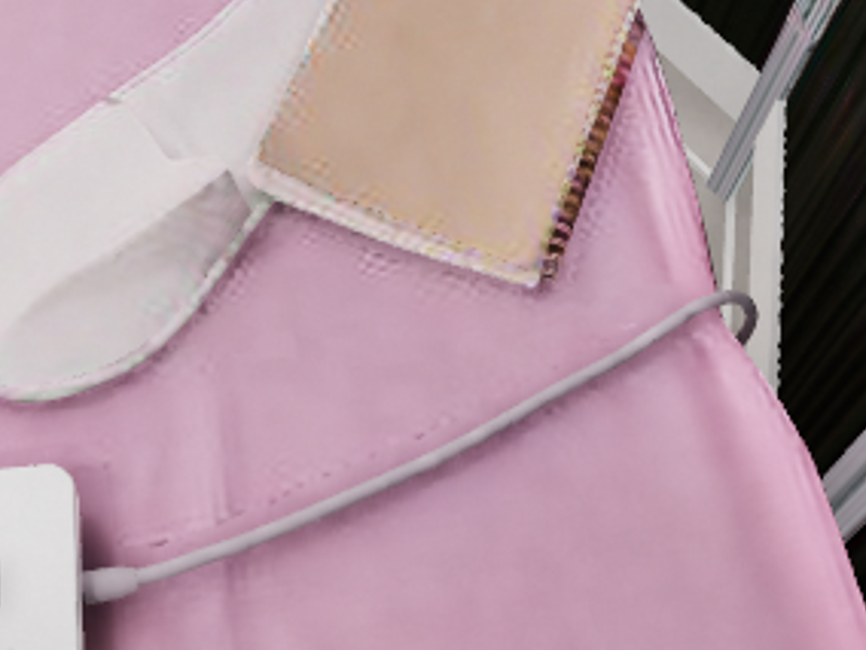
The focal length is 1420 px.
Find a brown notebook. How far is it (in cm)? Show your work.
Pixel: (428, 138)
Edges: (314, 27), (609, 131)
Span in the image = √((609 - 314)² + (131 - 27)²) = 313 px
Actual span ≈ 15.5 cm
Distance from the camera = focal length × actual span / span in the image = 1420 × 15.5 / 313 = 70.3 cm
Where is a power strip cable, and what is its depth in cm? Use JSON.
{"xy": [166, 572], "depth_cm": 54.4}
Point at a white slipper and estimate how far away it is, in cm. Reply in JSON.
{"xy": [28, 306], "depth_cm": 59.5}
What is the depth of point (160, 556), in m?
0.563
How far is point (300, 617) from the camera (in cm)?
55.6
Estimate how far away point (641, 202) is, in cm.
68.5
